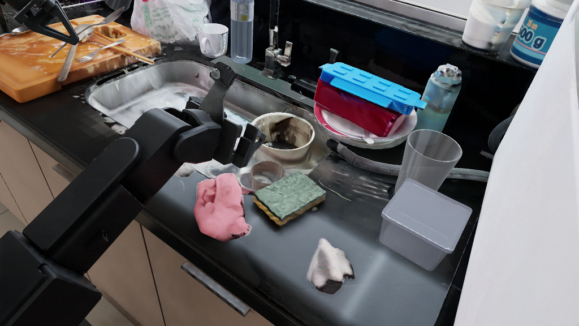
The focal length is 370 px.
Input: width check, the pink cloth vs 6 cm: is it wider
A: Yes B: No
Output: A
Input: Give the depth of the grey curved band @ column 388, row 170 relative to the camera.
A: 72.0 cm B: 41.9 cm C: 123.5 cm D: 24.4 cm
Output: A
